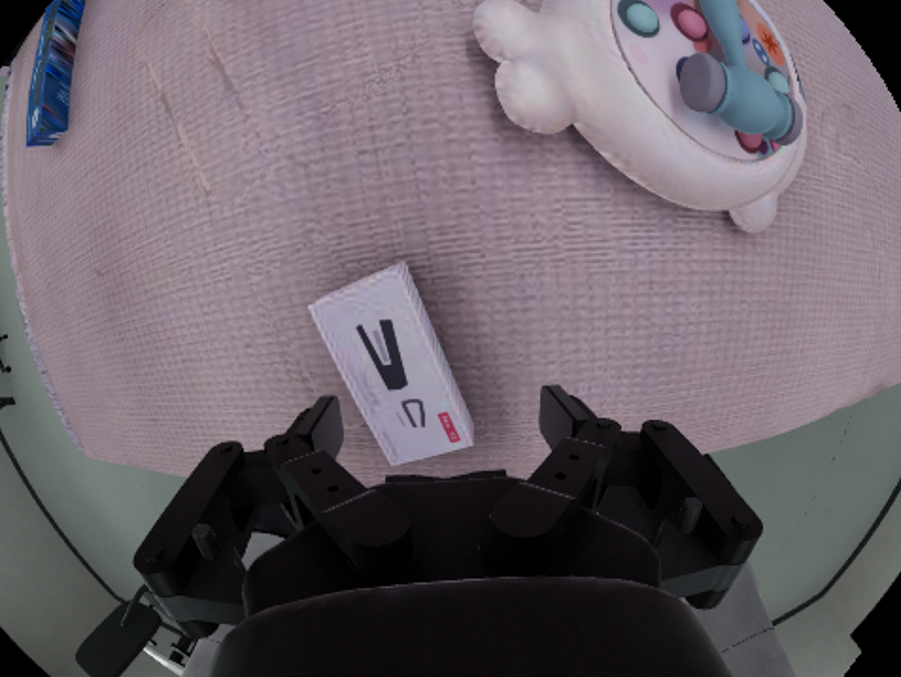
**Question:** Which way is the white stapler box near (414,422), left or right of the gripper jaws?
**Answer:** left

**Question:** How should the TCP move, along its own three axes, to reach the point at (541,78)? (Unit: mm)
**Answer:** 50 to the right, 158 up, 22 forward

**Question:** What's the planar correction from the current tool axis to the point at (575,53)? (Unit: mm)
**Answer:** 69 to the right, 175 up

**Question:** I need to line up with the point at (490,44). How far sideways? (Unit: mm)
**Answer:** 27 to the right

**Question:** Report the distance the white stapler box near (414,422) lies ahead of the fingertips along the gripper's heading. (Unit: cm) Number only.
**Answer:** 7.0

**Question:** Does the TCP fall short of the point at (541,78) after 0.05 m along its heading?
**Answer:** no

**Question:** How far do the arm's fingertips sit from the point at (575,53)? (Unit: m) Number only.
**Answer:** 0.189

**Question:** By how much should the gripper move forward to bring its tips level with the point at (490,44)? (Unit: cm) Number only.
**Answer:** 3.1

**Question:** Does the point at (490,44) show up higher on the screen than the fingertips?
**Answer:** yes

